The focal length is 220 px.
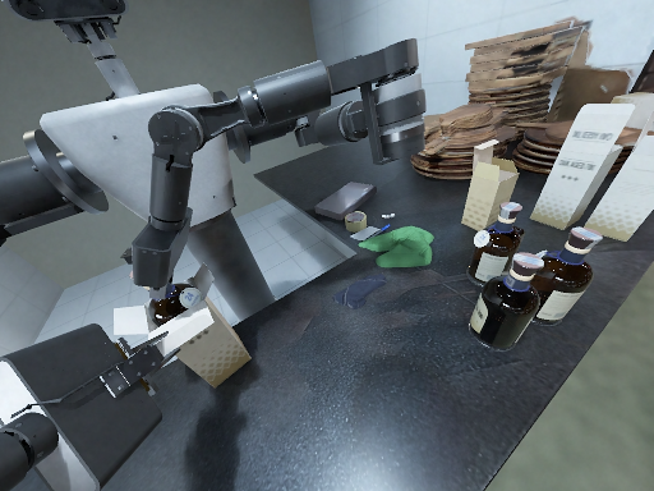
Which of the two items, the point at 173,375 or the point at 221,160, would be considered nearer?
the point at 221,160

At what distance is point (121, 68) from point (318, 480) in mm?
864

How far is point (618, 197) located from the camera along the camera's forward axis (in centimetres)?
64.7

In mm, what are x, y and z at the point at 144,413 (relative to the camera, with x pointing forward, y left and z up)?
(251, 206, -191)

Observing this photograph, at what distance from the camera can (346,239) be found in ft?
3.055

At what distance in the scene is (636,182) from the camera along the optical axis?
60.9 centimetres

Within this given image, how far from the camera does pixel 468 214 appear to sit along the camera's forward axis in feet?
2.763

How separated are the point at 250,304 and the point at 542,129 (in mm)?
1628

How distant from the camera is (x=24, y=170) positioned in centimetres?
41.0

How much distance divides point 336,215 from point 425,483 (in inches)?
34.51

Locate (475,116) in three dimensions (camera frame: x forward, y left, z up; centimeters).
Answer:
(113.9, -76.7, 66.2)

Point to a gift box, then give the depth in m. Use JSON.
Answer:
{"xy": [572, 193], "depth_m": 0.700}

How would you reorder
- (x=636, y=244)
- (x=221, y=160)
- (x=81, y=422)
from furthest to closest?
(x=636, y=244) > (x=221, y=160) > (x=81, y=422)

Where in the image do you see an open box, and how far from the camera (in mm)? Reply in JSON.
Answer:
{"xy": [496, 187], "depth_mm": 711}

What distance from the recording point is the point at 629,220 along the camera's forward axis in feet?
2.139

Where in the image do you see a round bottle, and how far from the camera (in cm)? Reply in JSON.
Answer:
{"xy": [161, 313], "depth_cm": 41.3}

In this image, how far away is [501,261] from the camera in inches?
22.32

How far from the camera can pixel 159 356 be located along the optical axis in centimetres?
27.0

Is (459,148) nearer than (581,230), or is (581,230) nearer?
(581,230)

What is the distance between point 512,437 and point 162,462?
0.677m
